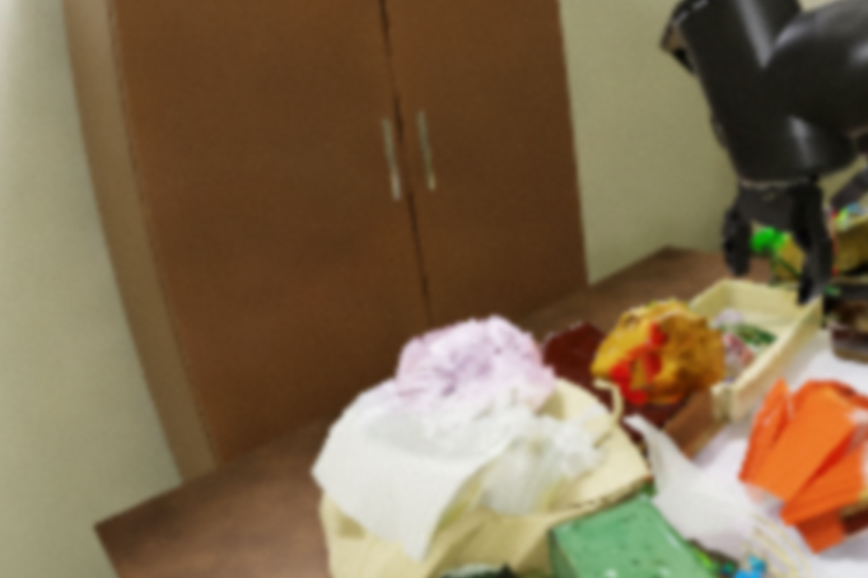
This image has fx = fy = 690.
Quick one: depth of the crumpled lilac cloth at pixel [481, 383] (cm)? ~76.7 centimetres
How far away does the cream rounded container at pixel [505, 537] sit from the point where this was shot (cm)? ~62.9 centimetres
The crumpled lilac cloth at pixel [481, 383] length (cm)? ~17.4 centimetres
